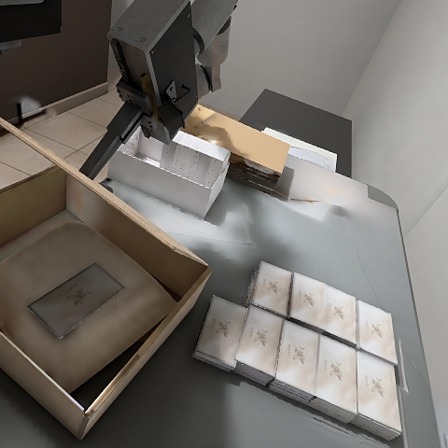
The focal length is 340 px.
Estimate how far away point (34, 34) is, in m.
0.489
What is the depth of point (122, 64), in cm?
33.3
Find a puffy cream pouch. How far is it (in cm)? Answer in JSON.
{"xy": [143, 292], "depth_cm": 40.9}
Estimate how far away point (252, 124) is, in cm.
177.1
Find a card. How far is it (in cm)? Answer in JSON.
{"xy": [59, 301], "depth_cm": 36.3}
